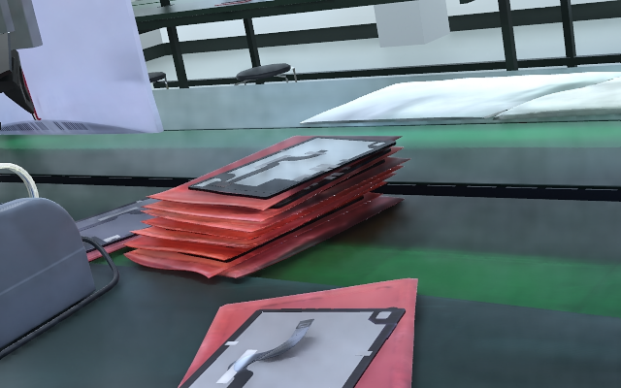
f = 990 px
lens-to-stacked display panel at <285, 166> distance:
4.1 feet.
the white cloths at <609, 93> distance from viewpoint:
5.0 feet.
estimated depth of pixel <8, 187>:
5.8 feet.
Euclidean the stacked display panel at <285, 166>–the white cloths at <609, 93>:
1.9 feet.
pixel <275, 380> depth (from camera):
2.6 feet.
